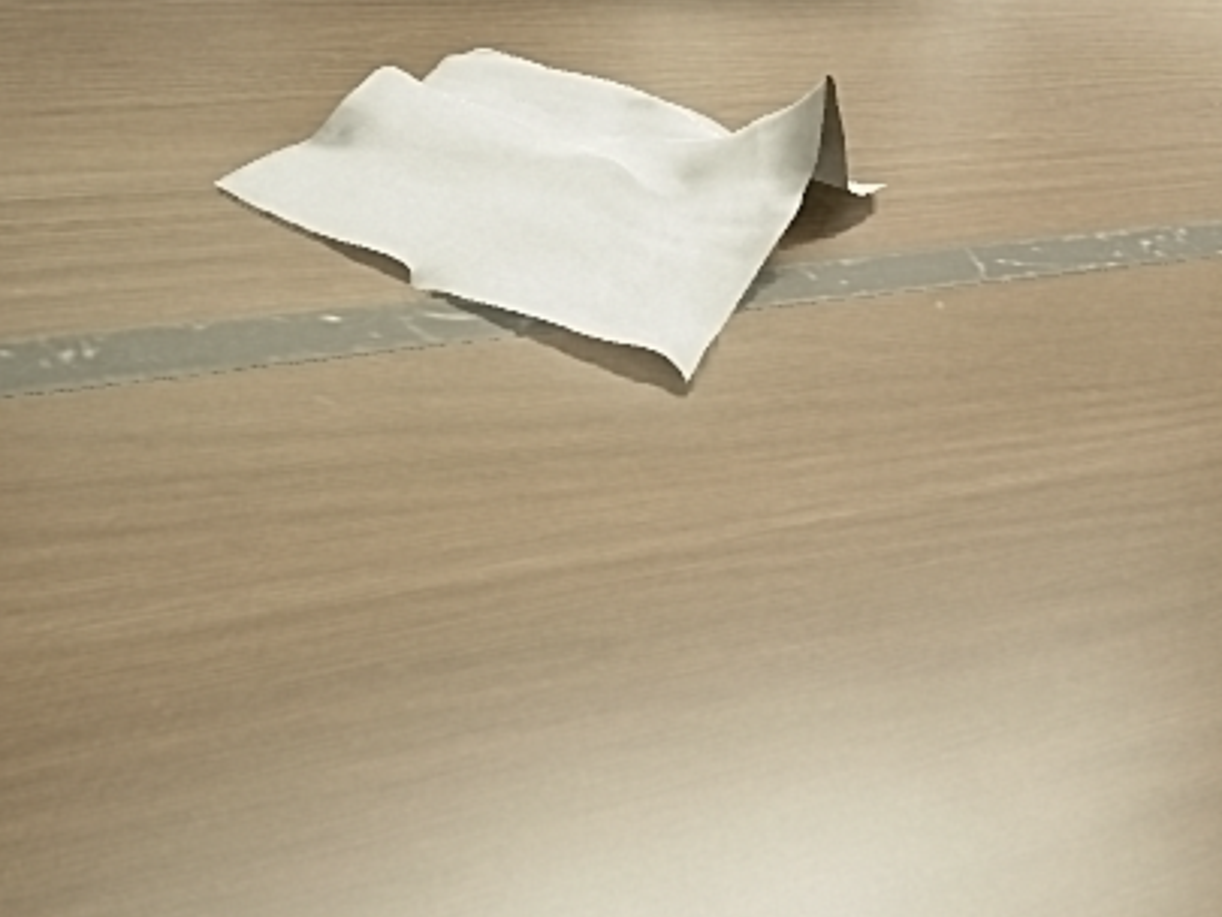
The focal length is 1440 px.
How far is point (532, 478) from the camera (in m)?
0.331
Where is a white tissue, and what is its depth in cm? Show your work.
Location: (490, 131)
Opposite edges: (217, 184), (784, 229)
Size in the image = sqrt((784 - 217)^2 + (229 - 184)^2) = 569 px
Real size: about 15.8 cm
Distance from the camera = focal length * real size / size in the image = 1440 * 15.8 / 569 = 40.0 cm
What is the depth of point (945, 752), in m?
0.293
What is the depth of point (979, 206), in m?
0.482
